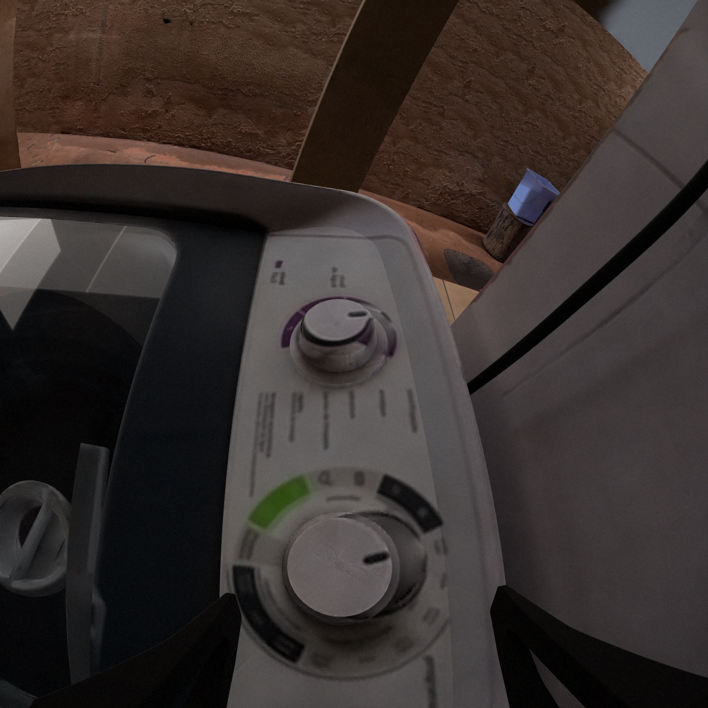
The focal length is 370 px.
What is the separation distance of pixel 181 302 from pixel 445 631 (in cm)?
25.5

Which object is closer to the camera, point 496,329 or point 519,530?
point 519,530

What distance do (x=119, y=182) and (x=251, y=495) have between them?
286 mm

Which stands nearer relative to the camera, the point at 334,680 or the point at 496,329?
the point at 334,680

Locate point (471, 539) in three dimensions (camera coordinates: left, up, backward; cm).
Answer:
(-5.7, -8.9, -15.6)

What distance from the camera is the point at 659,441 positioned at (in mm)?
147

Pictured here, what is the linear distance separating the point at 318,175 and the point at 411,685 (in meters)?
1.585

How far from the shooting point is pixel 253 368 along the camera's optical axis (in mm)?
220

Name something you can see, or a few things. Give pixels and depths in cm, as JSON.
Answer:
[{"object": "white washer knob", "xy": [353, 549], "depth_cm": 14.1}]

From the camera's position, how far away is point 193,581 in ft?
0.473

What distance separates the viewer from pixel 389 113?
120.0 centimetres

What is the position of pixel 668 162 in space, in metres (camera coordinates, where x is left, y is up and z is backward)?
(-0.197, 0.120, -0.147)

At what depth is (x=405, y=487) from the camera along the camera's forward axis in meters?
0.178

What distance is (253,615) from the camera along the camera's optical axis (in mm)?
137

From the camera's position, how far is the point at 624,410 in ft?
0.570

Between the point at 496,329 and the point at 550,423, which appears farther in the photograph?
the point at 496,329

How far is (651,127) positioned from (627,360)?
0.531ft

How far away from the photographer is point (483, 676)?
0.114 meters
